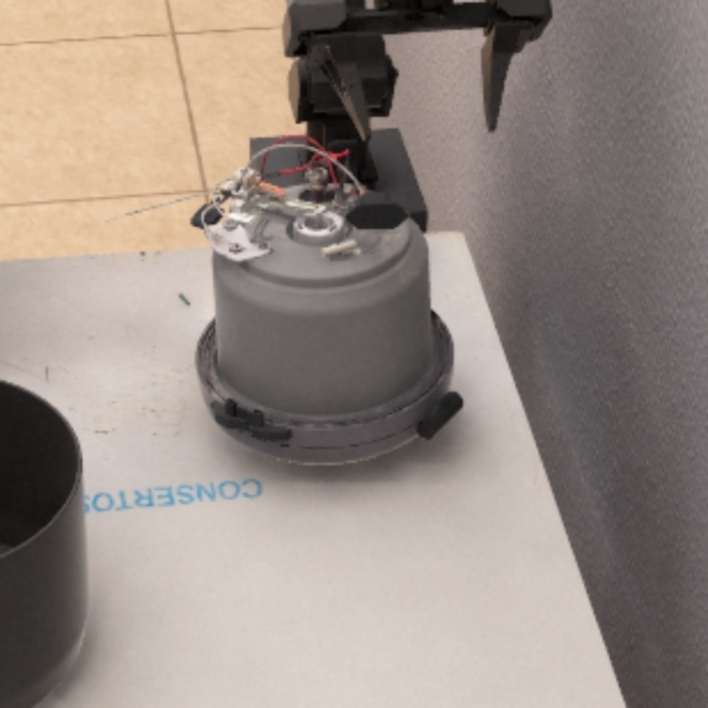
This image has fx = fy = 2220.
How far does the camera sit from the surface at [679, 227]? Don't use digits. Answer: One hundred fifty-eight centimetres.
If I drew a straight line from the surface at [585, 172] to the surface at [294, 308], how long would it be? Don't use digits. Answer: Thirty-six centimetres.
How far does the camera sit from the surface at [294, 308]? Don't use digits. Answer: One hundred fifty-eight centimetres.
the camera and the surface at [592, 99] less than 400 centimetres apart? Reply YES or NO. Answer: YES.
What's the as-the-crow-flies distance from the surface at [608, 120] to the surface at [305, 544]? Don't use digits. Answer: Forty-two centimetres.
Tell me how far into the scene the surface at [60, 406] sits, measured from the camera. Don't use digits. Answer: One hundred seventy-three centimetres.
